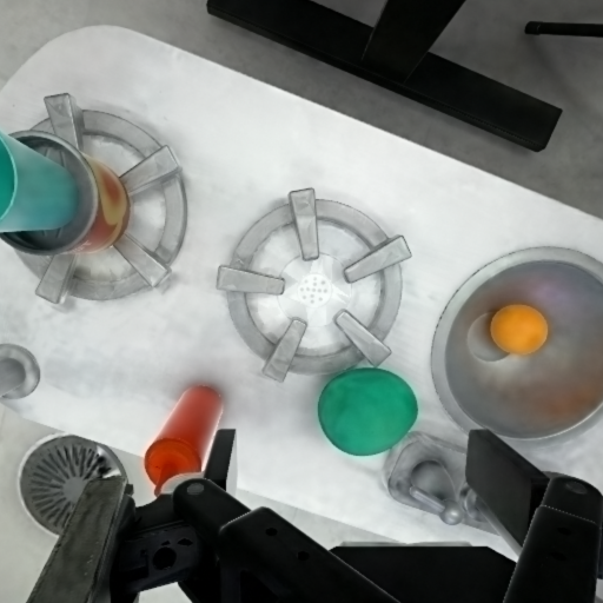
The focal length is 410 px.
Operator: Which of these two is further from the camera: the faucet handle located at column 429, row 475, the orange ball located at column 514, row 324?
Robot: The orange ball.
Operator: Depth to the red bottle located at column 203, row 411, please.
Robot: 279 millimeters.
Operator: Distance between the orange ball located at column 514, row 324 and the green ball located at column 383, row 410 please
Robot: 162 millimeters.
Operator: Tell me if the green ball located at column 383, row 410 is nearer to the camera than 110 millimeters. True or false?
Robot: False.
